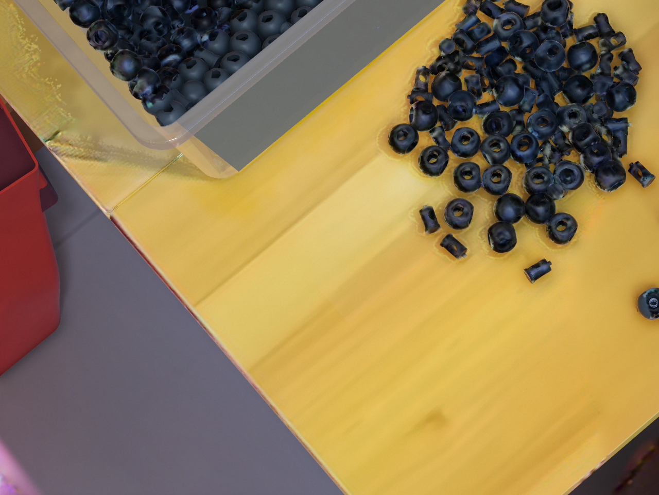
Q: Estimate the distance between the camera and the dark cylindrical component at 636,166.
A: About 1085 mm.
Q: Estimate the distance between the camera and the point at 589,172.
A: About 1087 mm.
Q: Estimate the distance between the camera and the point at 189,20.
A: About 1116 mm.
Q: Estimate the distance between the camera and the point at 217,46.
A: About 1082 mm.
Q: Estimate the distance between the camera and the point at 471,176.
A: About 1087 mm.
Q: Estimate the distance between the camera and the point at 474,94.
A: About 1113 mm.
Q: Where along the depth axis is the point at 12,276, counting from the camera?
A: About 1456 mm.
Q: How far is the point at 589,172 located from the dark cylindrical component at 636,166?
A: About 26 mm.
